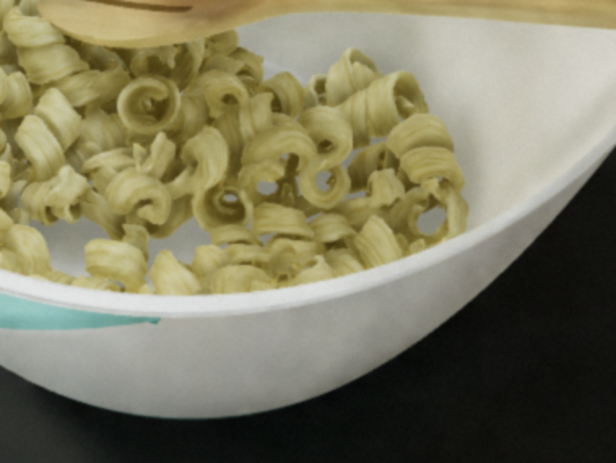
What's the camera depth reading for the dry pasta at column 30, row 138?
About 142 cm.
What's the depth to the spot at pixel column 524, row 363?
142 cm or so.
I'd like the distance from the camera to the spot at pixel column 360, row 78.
145 cm or so.
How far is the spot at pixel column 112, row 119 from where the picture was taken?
Roughly 144 cm.
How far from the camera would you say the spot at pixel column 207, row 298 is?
Roughly 123 cm from the viewpoint.
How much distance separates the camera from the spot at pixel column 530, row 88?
Close to 141 cm.
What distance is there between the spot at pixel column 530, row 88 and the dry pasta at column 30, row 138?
Close to 15 cm.
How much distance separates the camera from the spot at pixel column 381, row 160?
145 cm from the camera.
